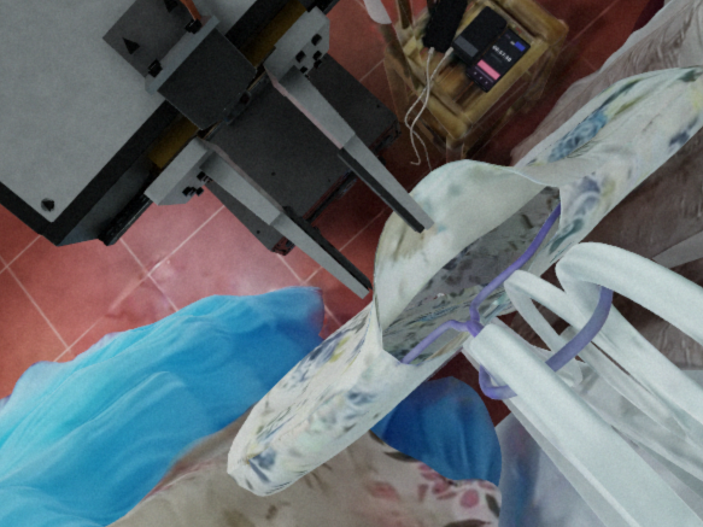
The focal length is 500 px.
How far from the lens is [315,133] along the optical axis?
137.0 cm

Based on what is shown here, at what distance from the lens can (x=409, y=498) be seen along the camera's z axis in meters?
0.646

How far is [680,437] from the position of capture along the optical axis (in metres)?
0.209

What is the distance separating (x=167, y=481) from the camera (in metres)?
0.445

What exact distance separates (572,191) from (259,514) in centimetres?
38.5

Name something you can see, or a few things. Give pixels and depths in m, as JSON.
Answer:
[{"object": "wooden chair", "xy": [552, 33], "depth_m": 1.222}, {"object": "purple hanger", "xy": [470, 326], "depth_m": 0.218}, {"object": "black power bank", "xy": [480, 29], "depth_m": 1.230}]

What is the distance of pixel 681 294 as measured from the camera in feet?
0.340

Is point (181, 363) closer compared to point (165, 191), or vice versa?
point (165, 191)

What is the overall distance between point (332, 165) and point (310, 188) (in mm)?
86

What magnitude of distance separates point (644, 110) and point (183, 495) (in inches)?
17.07

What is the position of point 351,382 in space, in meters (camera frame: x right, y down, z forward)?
(0.000, 0.064, 0.263)

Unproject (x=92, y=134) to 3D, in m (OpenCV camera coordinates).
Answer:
(-0.084, -0.042, 0.169)

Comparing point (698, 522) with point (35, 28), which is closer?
point (698, 522)

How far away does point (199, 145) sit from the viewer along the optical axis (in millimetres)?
174

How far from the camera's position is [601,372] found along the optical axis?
0.240m

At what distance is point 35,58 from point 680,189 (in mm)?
620

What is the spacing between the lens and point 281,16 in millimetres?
171

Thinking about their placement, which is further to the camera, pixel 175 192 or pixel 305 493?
pixel 305 493
